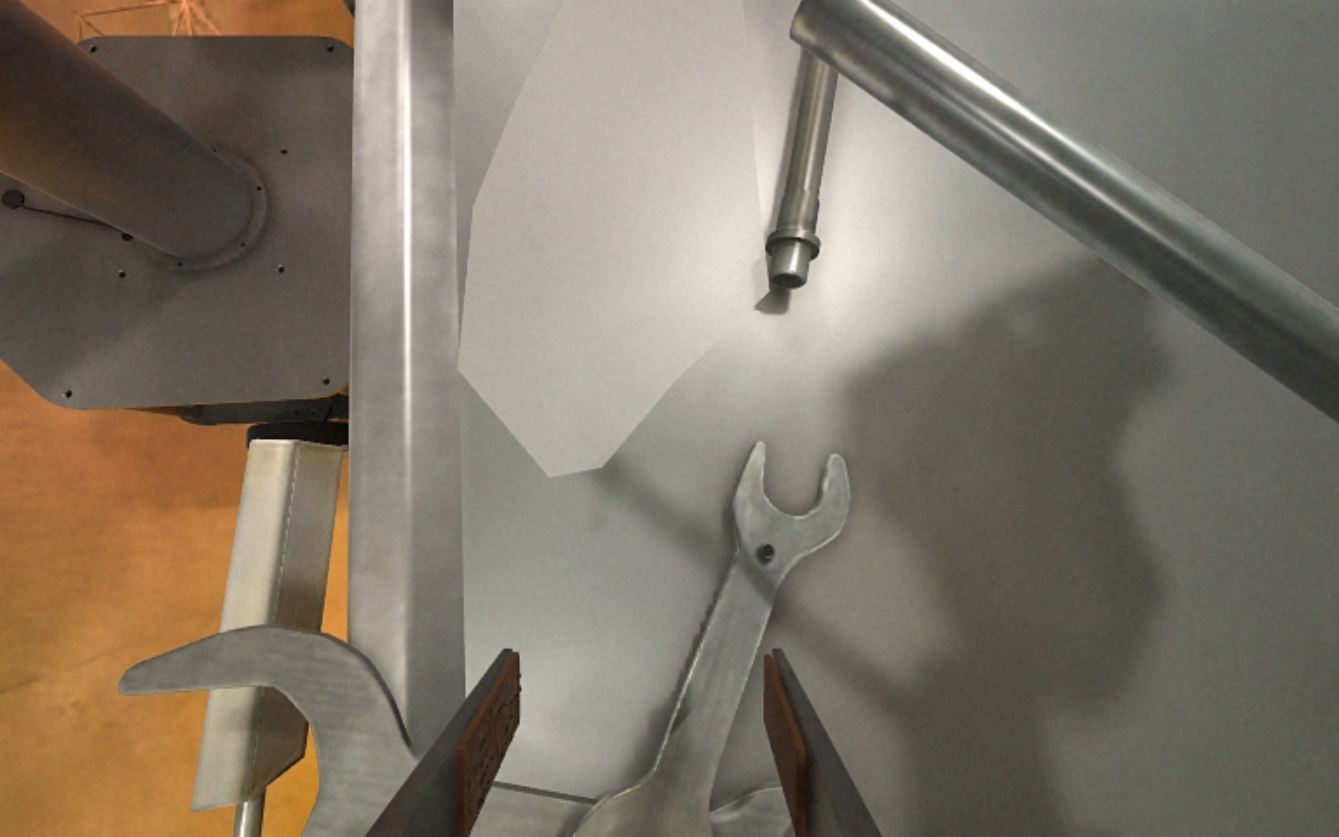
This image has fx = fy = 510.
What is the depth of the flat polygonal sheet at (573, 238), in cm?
29.1
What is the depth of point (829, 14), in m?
0.109
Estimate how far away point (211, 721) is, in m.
0.341
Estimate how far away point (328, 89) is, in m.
0.787
